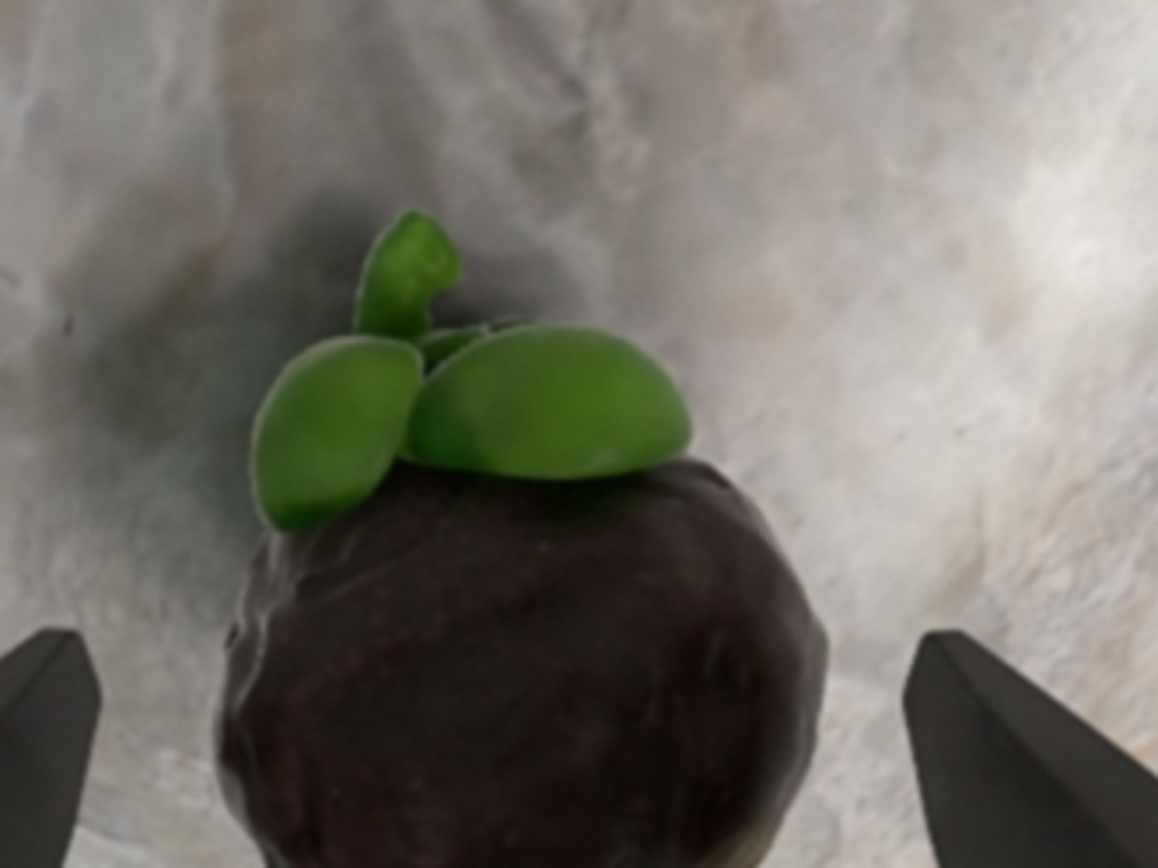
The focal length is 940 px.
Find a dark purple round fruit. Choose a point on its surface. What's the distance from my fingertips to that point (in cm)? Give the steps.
Where the fingertips would meet: at (499, 681), depth ≈ 9.2 cm
Dark purple round fruit: at (481, 789), depth ≈ 6.6 cm
Ahead = object depth − fingertip depth = 6.6 − 9.2 = -2.6 cm
Right of the fingertips ≈ -0.1 cm
Down from the fingertips ≈ 0.2 cm
Straight-line distance = √(ahead² + right² + down²) = √((-2.6)² + (-0.1)² + 0.2²) = 2.6 cm
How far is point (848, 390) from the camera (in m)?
0.112
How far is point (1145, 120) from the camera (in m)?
0.093
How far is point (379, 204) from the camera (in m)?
0.100
